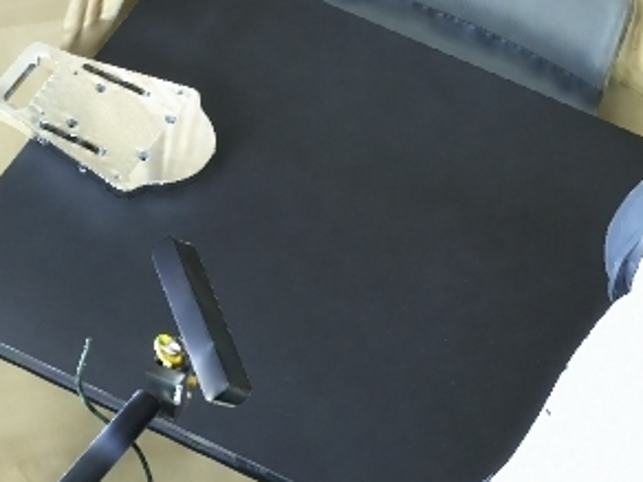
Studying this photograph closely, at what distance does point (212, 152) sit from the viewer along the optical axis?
7.087ft

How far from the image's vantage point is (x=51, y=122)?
2157 millimetres

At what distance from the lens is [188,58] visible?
227.7 cm

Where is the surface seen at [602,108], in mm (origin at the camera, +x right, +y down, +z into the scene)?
(405, -190, 2529)

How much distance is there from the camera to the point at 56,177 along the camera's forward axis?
2.129 meters

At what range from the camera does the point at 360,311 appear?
81.28 inches

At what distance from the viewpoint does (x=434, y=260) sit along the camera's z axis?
83.67 inches

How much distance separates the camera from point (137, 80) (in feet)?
7.275

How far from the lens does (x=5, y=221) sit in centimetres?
207.9

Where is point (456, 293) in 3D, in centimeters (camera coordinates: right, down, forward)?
(16.3, 6.4, 209.9)

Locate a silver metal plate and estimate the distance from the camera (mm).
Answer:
(137, 152), 2145 mm
